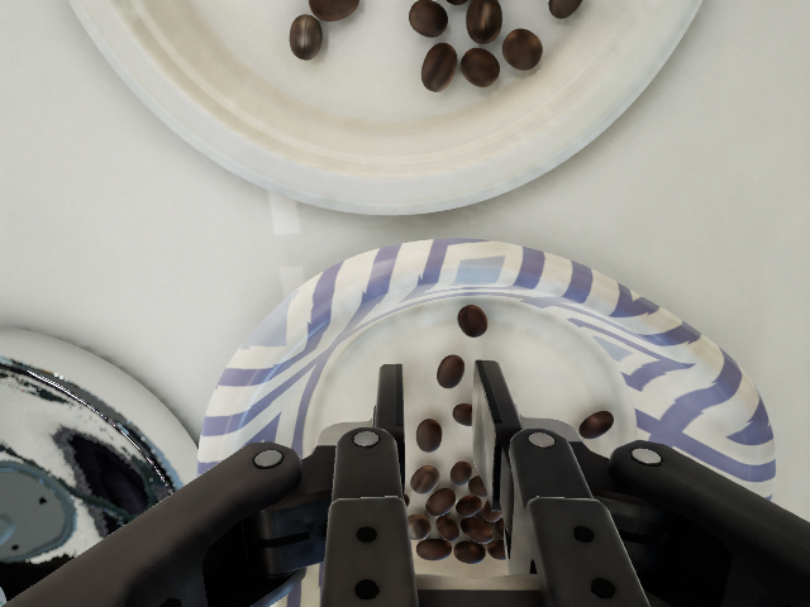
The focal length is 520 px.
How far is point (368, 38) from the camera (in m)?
0.130
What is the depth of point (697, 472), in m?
0.091
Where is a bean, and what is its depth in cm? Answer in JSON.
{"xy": [451, 373], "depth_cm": 15.5}
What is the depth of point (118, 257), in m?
0.149
